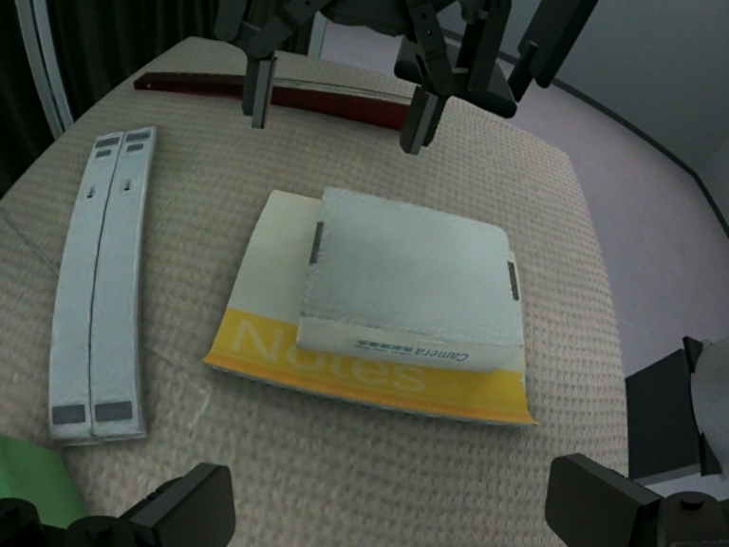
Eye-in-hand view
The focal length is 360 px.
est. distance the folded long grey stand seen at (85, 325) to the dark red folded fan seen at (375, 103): 0.318 m
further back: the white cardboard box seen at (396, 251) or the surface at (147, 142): the surface at (147, 142)
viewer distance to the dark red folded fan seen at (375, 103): 0.339 m
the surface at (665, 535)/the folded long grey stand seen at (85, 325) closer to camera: the surface at (665, 535)
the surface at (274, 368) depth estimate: 0.194 m
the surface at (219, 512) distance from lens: 0.069 m
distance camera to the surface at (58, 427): 0.134 m
